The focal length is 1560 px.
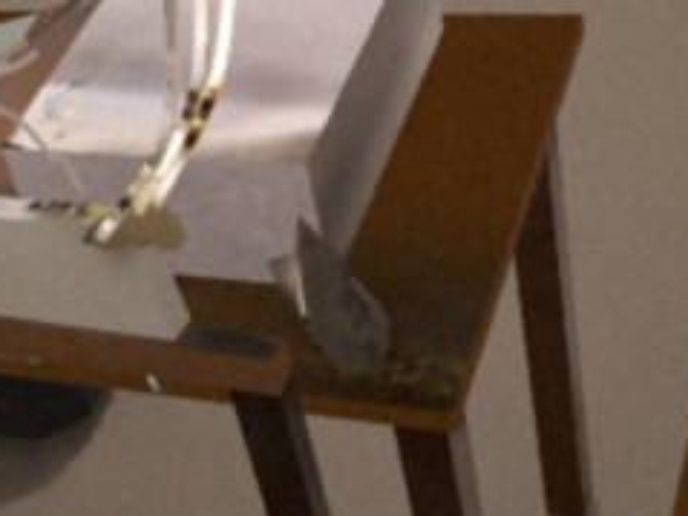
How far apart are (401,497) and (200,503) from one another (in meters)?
0.287

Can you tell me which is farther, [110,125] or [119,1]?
[119,1]

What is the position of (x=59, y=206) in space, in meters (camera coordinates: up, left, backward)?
(0.041, 0.225, -1.221)

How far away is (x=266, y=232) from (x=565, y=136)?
1394 millimetres

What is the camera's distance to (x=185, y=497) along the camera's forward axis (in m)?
2.238

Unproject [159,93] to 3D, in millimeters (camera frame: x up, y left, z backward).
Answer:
(152, 170, -1439)

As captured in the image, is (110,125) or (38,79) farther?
(38,79)

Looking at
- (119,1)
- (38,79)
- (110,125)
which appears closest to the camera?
(110,125)

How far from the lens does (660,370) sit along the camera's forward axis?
7.488 feet

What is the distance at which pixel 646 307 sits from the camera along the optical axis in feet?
7.804

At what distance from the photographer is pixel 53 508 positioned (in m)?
2.259

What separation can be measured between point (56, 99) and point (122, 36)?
108 millimetres

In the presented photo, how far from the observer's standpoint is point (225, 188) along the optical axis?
137.0cm

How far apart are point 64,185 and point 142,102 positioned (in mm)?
106

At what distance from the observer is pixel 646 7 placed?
294.1 cm

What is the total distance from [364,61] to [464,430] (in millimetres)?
349

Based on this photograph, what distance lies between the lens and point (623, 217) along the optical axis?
2.531 meters

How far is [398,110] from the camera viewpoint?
1562 mm

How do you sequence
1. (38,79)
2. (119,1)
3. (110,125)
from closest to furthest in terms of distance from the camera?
(110,125)
(119,1)
(38,79)

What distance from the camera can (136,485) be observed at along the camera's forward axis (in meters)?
2.268

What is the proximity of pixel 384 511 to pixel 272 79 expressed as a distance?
90.7cm

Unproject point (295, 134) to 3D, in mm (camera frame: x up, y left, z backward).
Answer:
(107, 42, -1357)
